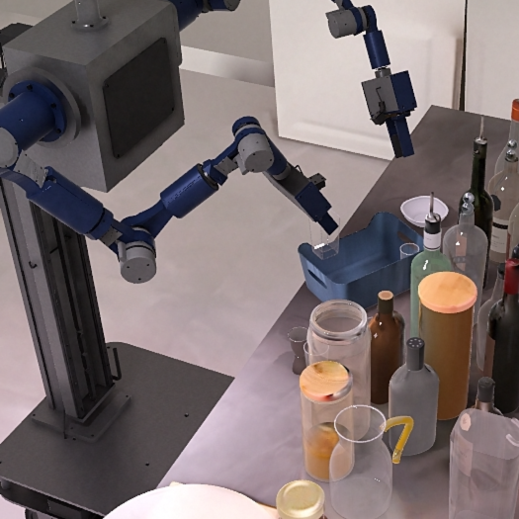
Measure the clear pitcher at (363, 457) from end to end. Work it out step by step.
Real span ≈ 19.6 cm
Edges: (346, 518), (377, 409)
Apparent span = √((377 - 346)² + (518 - 409)²) = 113 px
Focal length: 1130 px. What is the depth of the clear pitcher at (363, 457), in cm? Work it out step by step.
Distance from the camera = focal length × real span / apparent span = 1130 × 19.6 / 113 = 196.0 cm
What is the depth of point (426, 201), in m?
2.58
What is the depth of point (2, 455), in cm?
269.8
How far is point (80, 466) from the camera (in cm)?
267.2
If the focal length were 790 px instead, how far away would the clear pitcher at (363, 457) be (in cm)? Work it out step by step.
Distance from the camera = focal length × real span / apparent span = 790 × 19.6 / 113 = 137.0 cm
